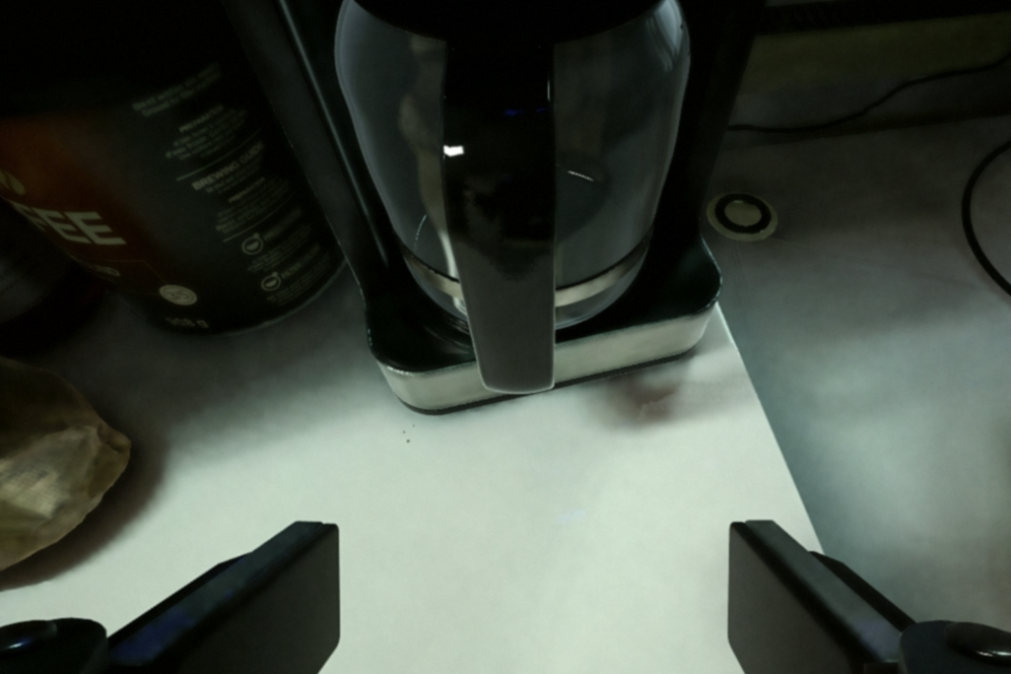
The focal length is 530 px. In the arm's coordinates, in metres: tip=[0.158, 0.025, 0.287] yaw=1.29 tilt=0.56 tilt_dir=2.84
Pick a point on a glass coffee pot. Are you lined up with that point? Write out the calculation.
Glass coffee pot: pixel (539, 160)
Where the gripper would land: (549, 637)
Gap right in the picture ≈ -0.001 m
Gap up in the picture ≈ 0.098 m
Picture right, in the arm's axes = (cos(yaw), sin(yaw)) = (cos(1.29), sin(1.29)) = (0.277, 0.961)
Picture up, in the arm's axes = (-sin(yaw), cos(yaw)) = (-0.961, 0.277)
Move = gap right · picture right + gap up · picture up = -0.001 · (0.277, 0.961) + 0.098 · (-0.961, 0.277) = (-0.094, 0.026) m
New position = tip + move = (0.158, 0.025) + (-0.094, 0.026) = (0.064, 0.051) m
Length of the move = √((-0.094)² + 0.026²) = 0.098 m
Lined up (within 0.02 m)? 0.098 ≥ 0.02, so no
